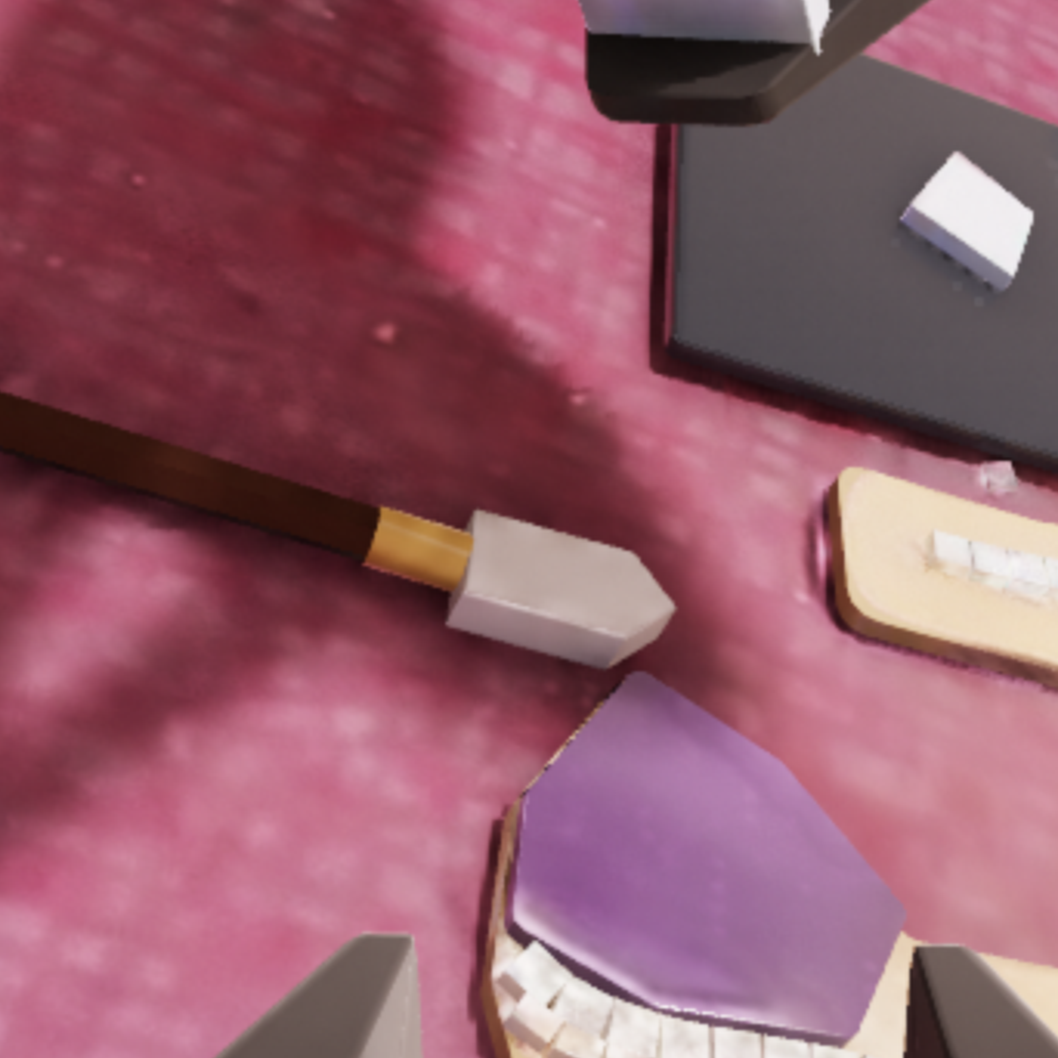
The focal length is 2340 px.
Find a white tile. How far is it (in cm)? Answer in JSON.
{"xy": [979, 218], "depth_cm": 35.3}
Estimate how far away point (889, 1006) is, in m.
0.259
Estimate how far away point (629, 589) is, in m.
0.277
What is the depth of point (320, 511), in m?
0.267
